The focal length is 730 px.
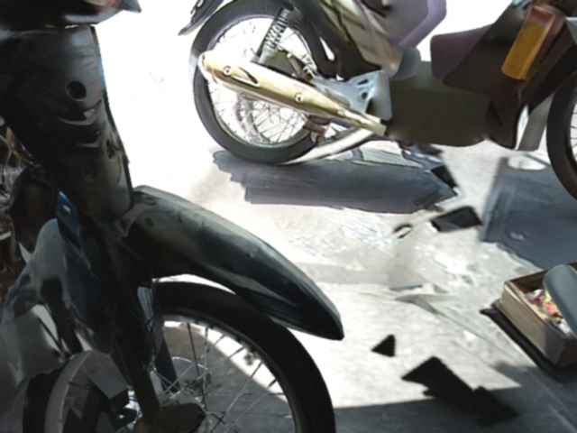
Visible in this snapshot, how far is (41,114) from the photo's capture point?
991 mm

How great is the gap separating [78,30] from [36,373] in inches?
21.92

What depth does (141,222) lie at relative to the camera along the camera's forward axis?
104.7cm

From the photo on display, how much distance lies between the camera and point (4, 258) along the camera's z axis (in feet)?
4.766

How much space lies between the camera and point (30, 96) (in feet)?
3.228

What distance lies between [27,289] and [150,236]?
0.235 metres

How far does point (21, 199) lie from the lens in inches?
45.43

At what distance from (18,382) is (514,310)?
125.1 centimetres

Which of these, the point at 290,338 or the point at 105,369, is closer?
the point at 105,369

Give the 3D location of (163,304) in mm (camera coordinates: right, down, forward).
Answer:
(-196, 138, 1137)

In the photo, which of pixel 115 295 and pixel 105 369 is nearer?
pixel 105 369

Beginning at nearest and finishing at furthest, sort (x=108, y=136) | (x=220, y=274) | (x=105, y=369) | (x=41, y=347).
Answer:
(x=105, y=369) < (x=108, y=136) < (x=220, y=274) < (x=41, y=347)

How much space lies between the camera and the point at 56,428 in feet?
4.036

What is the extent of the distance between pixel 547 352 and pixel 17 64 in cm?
141.3

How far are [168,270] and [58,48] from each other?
1.157ft

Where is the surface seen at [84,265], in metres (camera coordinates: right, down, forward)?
(-0.308, 0.074, 1.096)

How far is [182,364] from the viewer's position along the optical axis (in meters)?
1.691

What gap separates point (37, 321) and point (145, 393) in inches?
8.02

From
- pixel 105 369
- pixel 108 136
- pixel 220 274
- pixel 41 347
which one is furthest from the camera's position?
pixel 41 347

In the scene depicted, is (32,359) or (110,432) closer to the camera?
(110,432)

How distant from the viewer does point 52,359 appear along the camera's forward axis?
1158mm

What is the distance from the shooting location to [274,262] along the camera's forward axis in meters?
1.090

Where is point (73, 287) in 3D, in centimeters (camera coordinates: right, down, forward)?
(-32.4, 10.7, 109.4)
